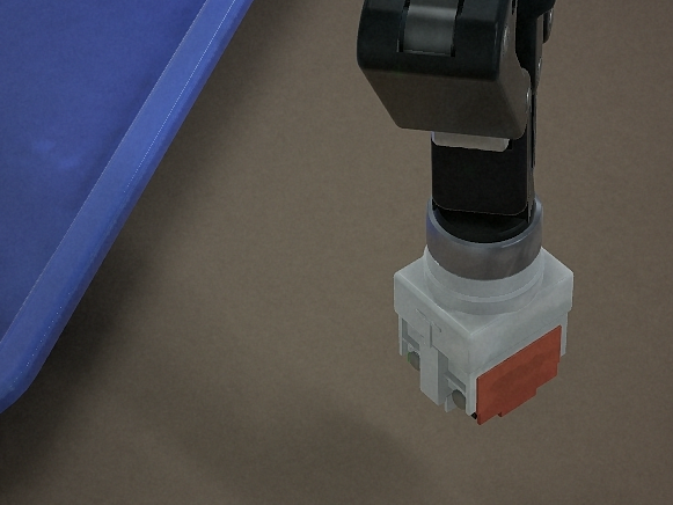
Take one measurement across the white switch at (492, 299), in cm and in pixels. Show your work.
Real size ~ 4.6 cm
Edge pixels: (398, 325), (573, 277)
Size in pixels = sqrt((573 - 398)**2 + (325 - 277)**2) = 181 px
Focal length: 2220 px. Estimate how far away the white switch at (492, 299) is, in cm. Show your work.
Depth = focal length * real size / size in pixels = 2220 * 4.6 / 181 = 56.4 cm
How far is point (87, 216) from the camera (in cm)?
64.6
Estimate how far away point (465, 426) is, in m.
0.618
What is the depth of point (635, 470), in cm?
60.5
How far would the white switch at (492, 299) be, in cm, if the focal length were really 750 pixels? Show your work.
Depth = focal length * real size / size in pixels = 750 * 4.6 / 181 = 19.1 cm
